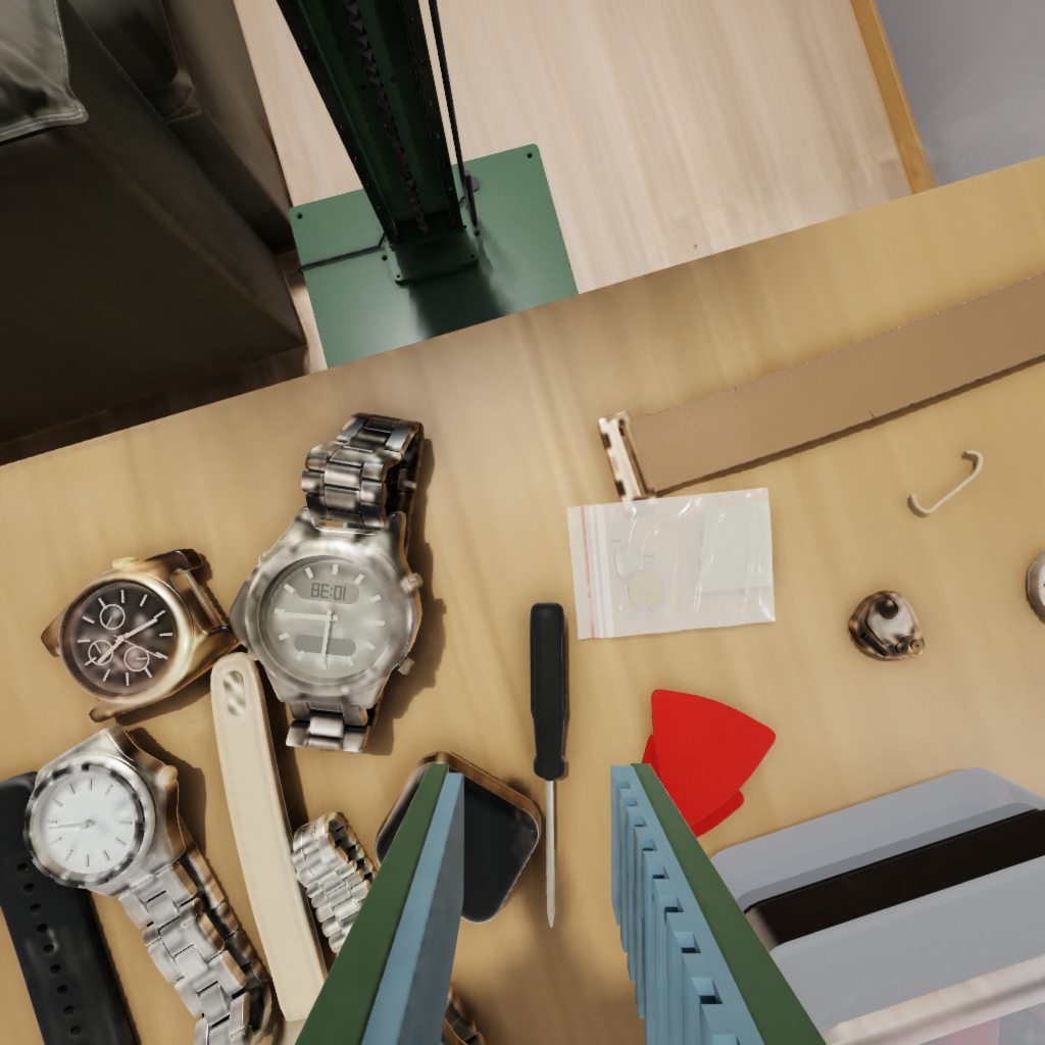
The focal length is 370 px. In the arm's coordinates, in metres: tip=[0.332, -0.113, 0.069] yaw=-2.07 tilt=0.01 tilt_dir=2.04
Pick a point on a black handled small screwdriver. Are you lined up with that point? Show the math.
Black handled small screwdriver: pixel (549, 707)
Spot straight below the gripper: (534, 722)
Error right in the picture ≈ 0.004 m
Error up in the picture ≈ 0.006 m
Picture right, in the arm's axes = (cos(yaw), sin(yaw)) = (cos(-2.07), sin(-2.07)) = (-0.479, -0.878)
Picture up, in the arm's axes = (-sin(yaw), cos(yaw)) = (0.878, -0.479)
Move = error right · picture right + error up · picture up = 0.004 · (-0.479, -0.878) + 0.006 · (0.878, -0.479) = (0.003, -0.006) m
Target = tip + move = (0.332, -0.113) + (0.003, -0.006) = (0.335, -0.119) m
Distance to move = √(0.003² + (-0.006)²) = 0.007 m
Lined up (within 0.02 m)? 0.007 < 0.02, so yes
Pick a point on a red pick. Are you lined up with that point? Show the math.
Red pick: pixel (710, 753)
Spot straight below the gripper: (534, 722)
Error right in the picture ≈ 0.053 m
Error up in the picture ≈ -0.011 m
Picture right, in the arm's axes = (cos(yaw), sin(yaw)) = (cos(-2.07), sin(-2.07)) = (-0.479, -0.878)
Picture up, in the arm's axes = (-sin(yaw), cos(yaw)) = (0.878, -0.479)
Move = error right · picture right + error up · picture up = 0.053 · (-0.479, -0.878) + (-0.011) · (0.878, -0.479) = (-0.035, -0.041) m
Target = tip + move = (0.332, -0.113) + (-0.035, -0.041) = (0.297, -0.154) m
Distance to move = √((-0.035)² + (-0.041)²) = 0.054 m
Lined up (within 0.02 m)? 0.054 ≥ 0.02, so no
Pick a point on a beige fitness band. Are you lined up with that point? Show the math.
Beige fitness band: pixel (291, 969)
Spot straight below the gripper: (534, 722)
Error right in the picture ≈ -0.069 m
Error up in the picture ≈ -0.070 m
Picture right, in the arm's axes = (cos(yaw), sin(yaw)) = (cos(-2.07), sin(-2.07)) = (-0.479, -0.878)
Picture up, in the arm's axes = (-sin(yaw), cos(yaw)) = (0.878, -0.479)
Move = error right · picture right + error up · picture up = -0.069 · (-0.479, -0.878) + (-0.070) · (0.878, -0.479) = (-0.028, 0.094) m
Target = tip + move = (0.332, -0.113) + (-0.028, 0.094) = (0.304, -0.019) m
Distance to move = √((-0.028)² + 0.094²) = 0.098 m
Lined up (within 0.02 m)? 0.098 ≥ 0.02, so no
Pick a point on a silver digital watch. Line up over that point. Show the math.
Silver digital watch: pixel (362, 607)
Spot straight below the gripper: (534, 722)
Error right in the picture ≈ -0.043 m
Error up in the picture ≈ 0.036 m
Picture right, in the arm's axes = (cos(yaw), sin(yaw)) = (cos(-2.07), sin(-2.07)) = (-0.479, -0.878)
Picture up, in the arm's axes = (-sin(yaw), cos(yaw)) = (0.878, -0.479)
Move = error right · picture right + error up · picture up = -0.043 · (-0.479, -0.878) + 0.036 · (0.878, -0.479) = (0.052, 0.021) m
Target = tip + move = (0.332, -0.113) + (0.052, 0.021) = (0.384, -0.092) m
Distance to move = √(0.052² + 0.021²) = 0.056 m
Lined up already (within 0.02 m)? 0.056 ≥ 0.02, so no
